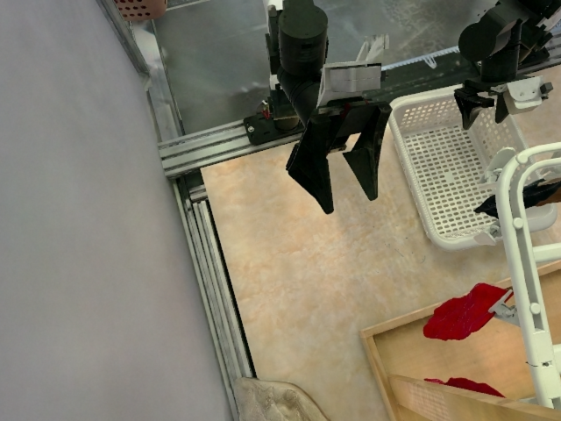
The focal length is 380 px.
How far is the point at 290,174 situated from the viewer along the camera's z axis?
19.26 inches

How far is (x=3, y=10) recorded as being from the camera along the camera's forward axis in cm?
35.5

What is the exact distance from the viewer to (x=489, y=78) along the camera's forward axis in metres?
0.646

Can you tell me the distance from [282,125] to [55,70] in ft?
1.674

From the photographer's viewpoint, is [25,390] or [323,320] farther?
[323,320]

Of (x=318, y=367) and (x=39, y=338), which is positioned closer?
(x=39, y=338)

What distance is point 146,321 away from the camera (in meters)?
0.473

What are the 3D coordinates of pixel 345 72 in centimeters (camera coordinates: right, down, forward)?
(6.7, -14.1, 38.2)

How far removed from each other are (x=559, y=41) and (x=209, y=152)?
0.972 metres

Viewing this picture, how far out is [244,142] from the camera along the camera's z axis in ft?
2.978

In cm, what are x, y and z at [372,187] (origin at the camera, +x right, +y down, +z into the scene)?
(12.1, -3.1, 48.9)

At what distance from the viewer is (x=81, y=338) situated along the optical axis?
312 mm

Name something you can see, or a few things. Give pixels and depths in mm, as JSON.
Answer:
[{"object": "red sock", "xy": [443, 320], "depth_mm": 512}, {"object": "white plastic basket", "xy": [451, 243], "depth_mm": 720}, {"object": "white clip hanger", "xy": [544, 370], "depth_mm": 320}]

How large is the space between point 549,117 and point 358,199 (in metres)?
0.533

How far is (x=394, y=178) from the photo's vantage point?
34.49 inches

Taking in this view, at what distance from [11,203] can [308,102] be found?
1.082 feet

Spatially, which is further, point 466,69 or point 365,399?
point 466,69

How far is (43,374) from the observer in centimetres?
25.3
